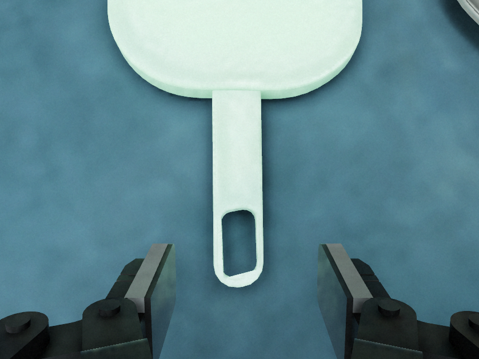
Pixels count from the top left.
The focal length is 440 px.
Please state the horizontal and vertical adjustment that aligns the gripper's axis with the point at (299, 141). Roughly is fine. 2 cm right; 3 cm up
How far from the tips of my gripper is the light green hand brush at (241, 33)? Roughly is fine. 10 cm
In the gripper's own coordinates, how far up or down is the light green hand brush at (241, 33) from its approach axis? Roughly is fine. 8 cm up
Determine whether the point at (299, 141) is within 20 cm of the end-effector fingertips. Yep
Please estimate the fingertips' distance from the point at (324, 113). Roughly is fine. 9 cm
